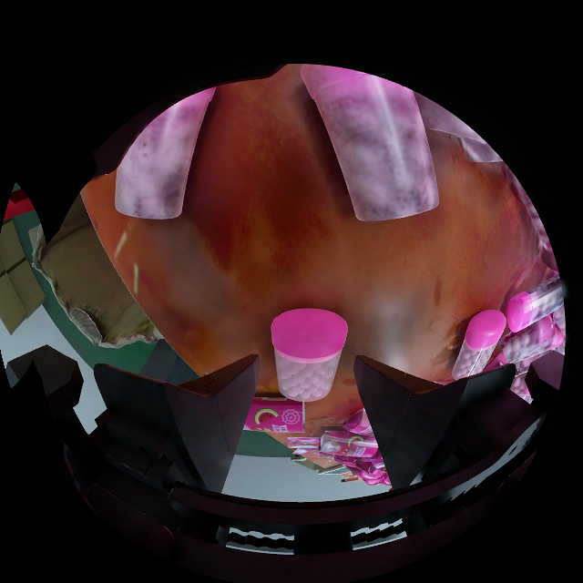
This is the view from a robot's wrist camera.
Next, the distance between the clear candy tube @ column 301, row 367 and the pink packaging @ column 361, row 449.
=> 179 millimetres
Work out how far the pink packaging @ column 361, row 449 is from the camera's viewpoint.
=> 176 millimetres
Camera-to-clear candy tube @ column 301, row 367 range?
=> 98 millimetres
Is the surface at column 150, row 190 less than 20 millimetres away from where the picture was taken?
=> no
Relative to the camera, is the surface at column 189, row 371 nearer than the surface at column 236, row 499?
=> no
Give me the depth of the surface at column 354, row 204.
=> 65 millimetres
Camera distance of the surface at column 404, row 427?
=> 51 millimetres
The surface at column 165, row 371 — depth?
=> 221 millimetres
